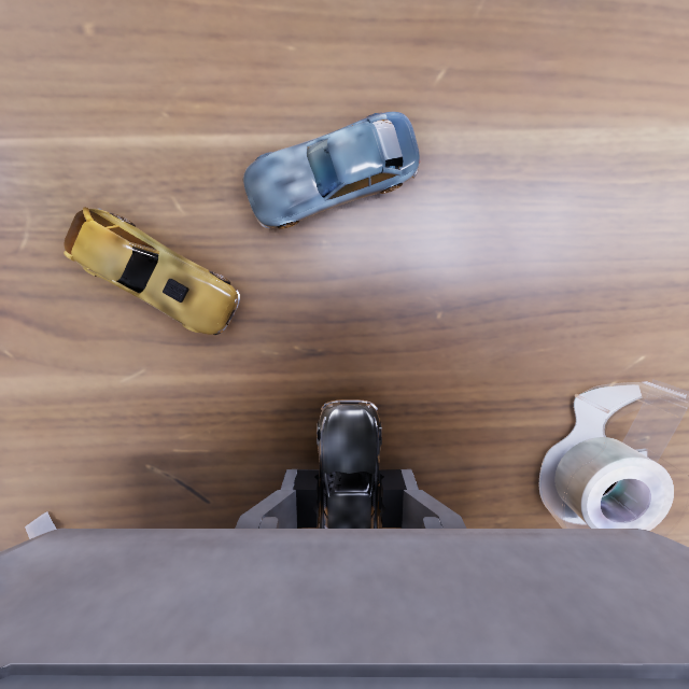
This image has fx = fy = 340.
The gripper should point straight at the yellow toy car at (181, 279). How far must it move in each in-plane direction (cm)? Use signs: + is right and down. (-7.2, -9.1)
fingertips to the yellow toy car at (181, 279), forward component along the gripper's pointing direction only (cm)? 0.6
